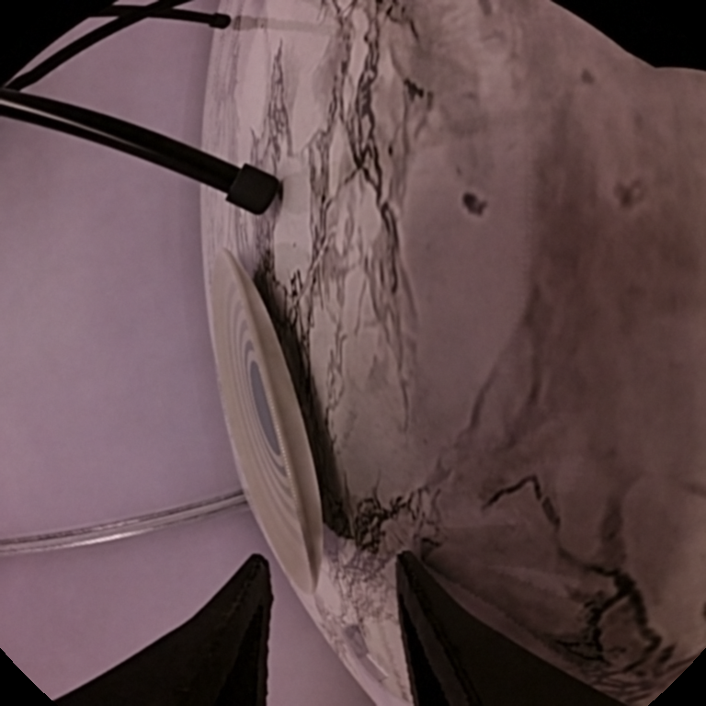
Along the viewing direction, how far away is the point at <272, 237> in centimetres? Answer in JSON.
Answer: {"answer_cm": 13.7}
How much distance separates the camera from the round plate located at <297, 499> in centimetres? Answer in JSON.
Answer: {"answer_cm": 9.5}
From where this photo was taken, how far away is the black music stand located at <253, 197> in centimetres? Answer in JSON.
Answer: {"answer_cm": 11.0}
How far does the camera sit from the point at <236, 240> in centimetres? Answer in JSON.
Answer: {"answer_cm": 20.1}
